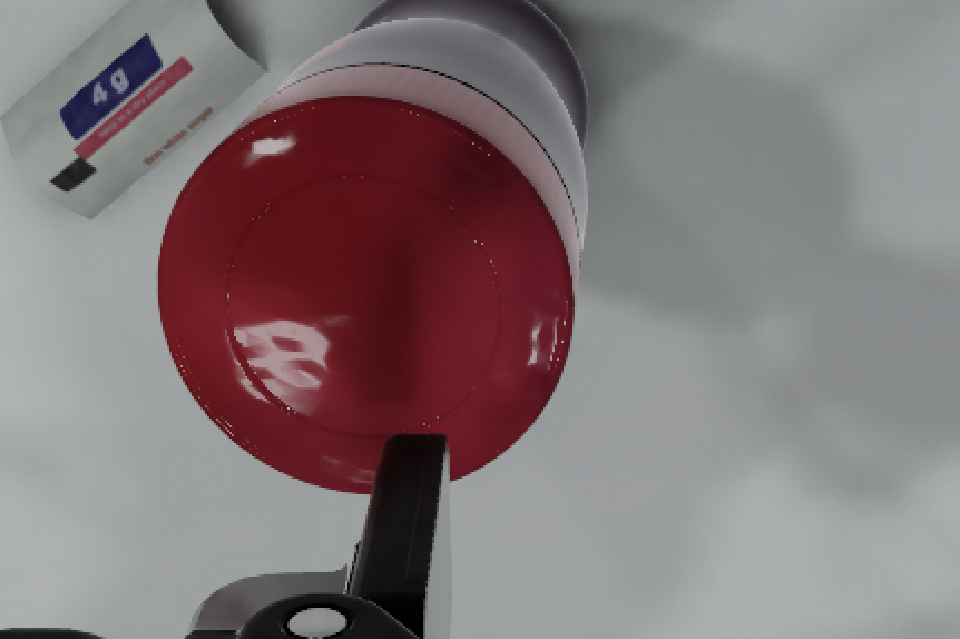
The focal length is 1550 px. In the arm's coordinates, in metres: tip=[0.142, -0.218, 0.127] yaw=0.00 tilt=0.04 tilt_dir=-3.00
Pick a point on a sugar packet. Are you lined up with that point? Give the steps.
Sugar packet: pixel (99, 114)
Where the gripper would land: (729, 184)
Gap right in the picture ≈ -0.117 m
Gap up in the picture ≈ 0.011 m
Picture right, in the arm's axes = (cos(yaw), sin(yaw)) = (cos(0.00), sin(0.00)) = (1.000, 0.000)
Picture up, in the arm's axes = (-sin(yaw), cos(yaw)) = (0.000, 1.000)
Move = gap right × picture right + gap up × picture up = -0.117 × (1.000, 0.000) + 0.011 × (0.000, 1.000) = (-0.117, 0.011) m
Goal = tip + move = (0.142, -0.218) + (-0.117, 0.011) = (0.025, -0.207) m
Distance to move = √((-0.117)² + 0.011²) = 0.118 m
Lined up (within 0.02 m)? 0.118 ≥ 0.02, so no
